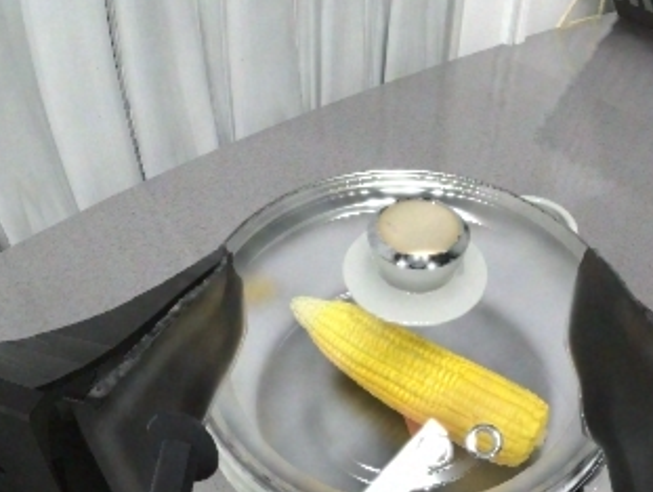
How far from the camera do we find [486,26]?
83.1 centimetres

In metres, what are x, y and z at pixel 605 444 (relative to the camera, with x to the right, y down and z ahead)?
(0.054, 0.042, 0.089)

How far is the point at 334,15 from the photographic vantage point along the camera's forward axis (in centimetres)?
62.7

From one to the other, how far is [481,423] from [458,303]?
2.17 inches

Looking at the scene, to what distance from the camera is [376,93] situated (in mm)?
725

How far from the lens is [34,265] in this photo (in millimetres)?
498

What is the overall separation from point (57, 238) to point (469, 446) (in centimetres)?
49.5

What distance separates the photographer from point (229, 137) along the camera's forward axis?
26.95 inches

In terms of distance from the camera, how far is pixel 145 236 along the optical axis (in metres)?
0.523

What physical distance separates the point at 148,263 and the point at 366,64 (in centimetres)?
46.7

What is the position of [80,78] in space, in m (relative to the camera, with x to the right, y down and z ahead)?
(-0.262, -0.161, 0.482)

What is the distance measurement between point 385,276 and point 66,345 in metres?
0.174

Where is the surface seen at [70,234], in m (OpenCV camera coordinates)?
(-0.285, -0.007, 0.531)

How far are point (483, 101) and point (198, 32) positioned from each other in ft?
1.338

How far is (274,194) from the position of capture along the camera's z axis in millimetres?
563

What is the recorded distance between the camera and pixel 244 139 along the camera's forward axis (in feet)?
2.122

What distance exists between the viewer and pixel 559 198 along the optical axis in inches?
20.96
